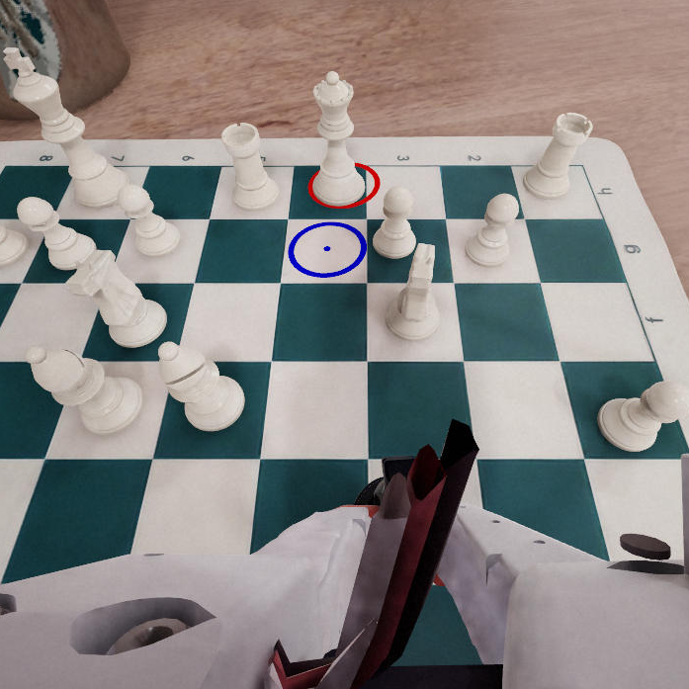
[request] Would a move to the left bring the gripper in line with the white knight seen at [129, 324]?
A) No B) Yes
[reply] B
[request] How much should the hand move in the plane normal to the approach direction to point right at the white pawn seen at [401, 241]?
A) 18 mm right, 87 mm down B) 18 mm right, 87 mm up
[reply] B
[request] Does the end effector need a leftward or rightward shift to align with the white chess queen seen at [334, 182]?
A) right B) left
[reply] B
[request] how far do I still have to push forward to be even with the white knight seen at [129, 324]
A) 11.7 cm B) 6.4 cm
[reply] B
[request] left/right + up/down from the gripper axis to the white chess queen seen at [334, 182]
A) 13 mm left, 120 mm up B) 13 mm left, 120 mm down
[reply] A
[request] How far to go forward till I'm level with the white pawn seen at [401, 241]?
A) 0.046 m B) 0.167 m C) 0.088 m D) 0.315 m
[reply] C
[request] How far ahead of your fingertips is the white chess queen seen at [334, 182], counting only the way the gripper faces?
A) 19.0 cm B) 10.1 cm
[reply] B
